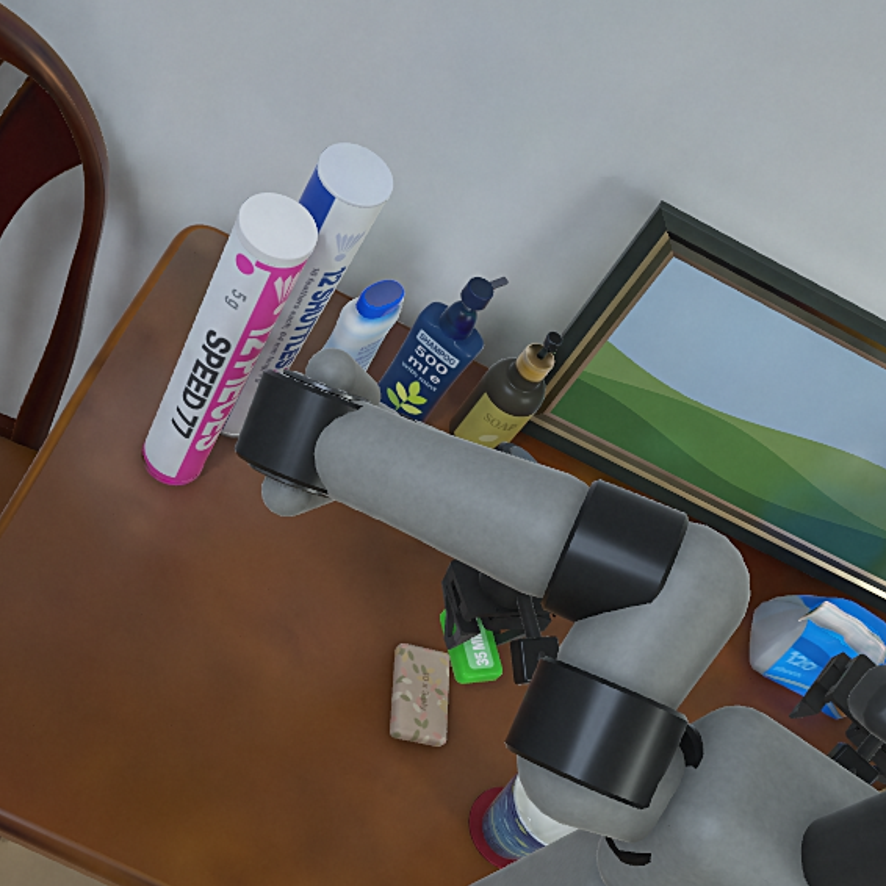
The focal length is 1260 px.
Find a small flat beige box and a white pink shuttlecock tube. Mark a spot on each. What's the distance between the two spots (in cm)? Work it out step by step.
Small flat beige box: at (423, 677), depth: about 131.6 cm
White pink shuttlecock tube: at (193, 393), depth: about 119.4 cm
Offset in the image plane: about 35.9 cm
Depth offset = 131.6 - 119.4 = 12.2 cm
Total distance = sqrt(offset in the image plane^2 + depth offset^2) = sqrt(35.9^2 + 12.2^2) = 37.9 cm
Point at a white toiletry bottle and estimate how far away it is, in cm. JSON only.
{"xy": [351, 332], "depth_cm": 129.2}
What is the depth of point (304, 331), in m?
1.229
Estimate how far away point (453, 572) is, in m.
1.214
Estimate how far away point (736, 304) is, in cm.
132.8
